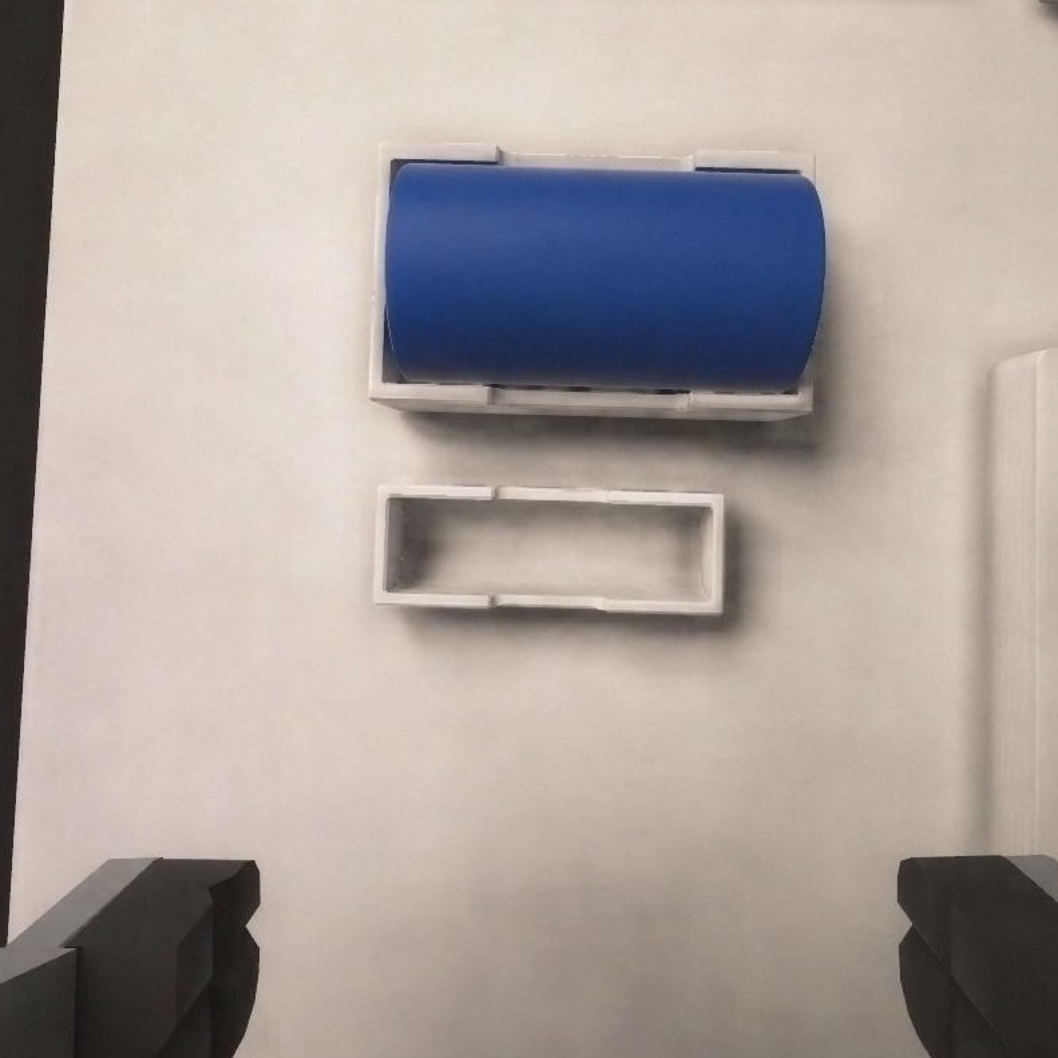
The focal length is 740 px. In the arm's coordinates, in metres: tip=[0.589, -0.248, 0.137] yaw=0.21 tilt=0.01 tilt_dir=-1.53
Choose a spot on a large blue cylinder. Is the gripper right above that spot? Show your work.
Large blue cylinder: pixel (590, 266)
Spot straight below the gripper: (572, 752)
Error right in the picture ~ 0.003 m
Error up in the picture ~ 0.075 m
Picture right, in the arm's axes = (cos(yaw), sin(yaw)) = (cos(0.21), sin(0.21)) = (0.978, 0.208)
Picture up, in the arm's axes = (-sin(yaw), cos(yaw)) = (-0.208, 0.978)
Move = error right * picture right + error up * picture up = 0.003 * (0.978, 0.208) + 0.075 * (-0.208, 0.978) = (-0.013, 0.074) m
Target = tip + move = (0.589, -0.248) + (-0.013, 0.074) = (0.576, -0.174) m
Distance to move = sqrt((-0.013)**2 + 0.074**2) = 0.075 m
Lined up (within 0.02 m)? 0.075 >= 0.02, so no
